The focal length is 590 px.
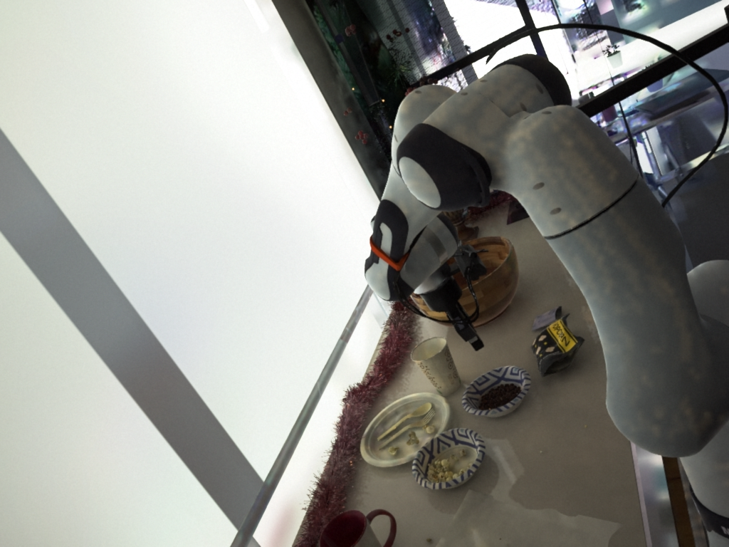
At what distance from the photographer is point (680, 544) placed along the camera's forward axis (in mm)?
858

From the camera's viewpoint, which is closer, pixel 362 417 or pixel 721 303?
pixel 721 303

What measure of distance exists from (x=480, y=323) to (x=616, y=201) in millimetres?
983

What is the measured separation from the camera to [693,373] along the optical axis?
544mm

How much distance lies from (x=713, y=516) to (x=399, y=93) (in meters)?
1.503

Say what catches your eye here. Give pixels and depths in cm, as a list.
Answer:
- bowl [483,382]: 127.7 cm
- white mug [364,535]: 94.0 cm
- patterned paper cup [433,352]: 137.7 cm

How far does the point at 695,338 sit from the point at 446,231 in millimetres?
513

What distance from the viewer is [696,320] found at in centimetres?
55.4

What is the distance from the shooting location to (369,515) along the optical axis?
3.244ft

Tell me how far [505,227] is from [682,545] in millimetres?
1292

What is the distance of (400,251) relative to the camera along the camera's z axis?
0.901m

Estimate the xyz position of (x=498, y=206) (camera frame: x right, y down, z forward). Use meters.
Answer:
(0.510, -0.256, 2.237)

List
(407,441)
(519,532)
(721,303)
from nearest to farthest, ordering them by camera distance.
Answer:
1. (721,303)
2. (519,532)
3. (407,441)

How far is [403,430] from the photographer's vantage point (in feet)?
4.228

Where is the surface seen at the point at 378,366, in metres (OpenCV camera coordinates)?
(0.037, 0.249, 1.577)

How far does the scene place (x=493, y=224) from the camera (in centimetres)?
210.1

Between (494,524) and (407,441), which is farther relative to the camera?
(407,441)

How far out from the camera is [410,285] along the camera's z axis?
100.5cm
